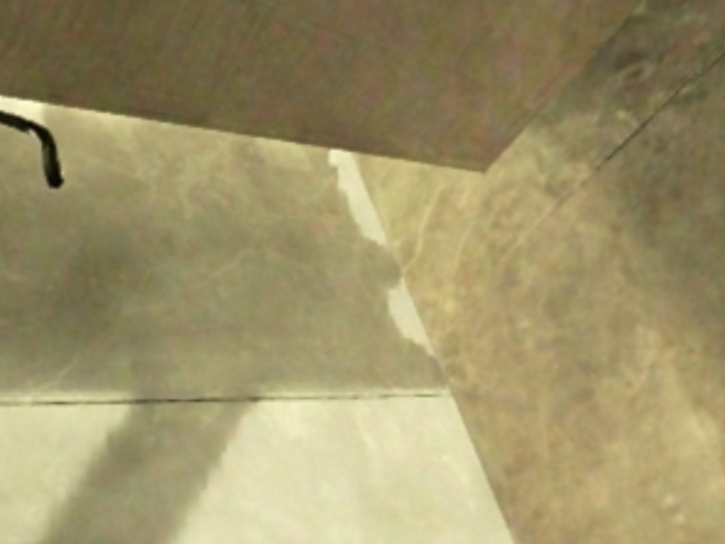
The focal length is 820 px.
From the viewpoint of this photo, the spot at pixel (638,398) is 69.0 centimetres away.
The spot at pixel (569,290) lies at a distance from the spot at pixel (638,398) of about 10.8 centimetres.
Of the spot at pixel (86,57) and the spot at pixel (571,481), the camera is farther from the spot at pixel (571,481).
Out of the spot at pixel (380,309) and the spot at pixel (569,290), the one further from the camera is the spot at pixel (380,309).
From the lens, the spot at pixel (660,84) is about 68.3 centimetres away.
The spot at pixel (664,155) lies at roughly 67.8 centimetres from the camera.
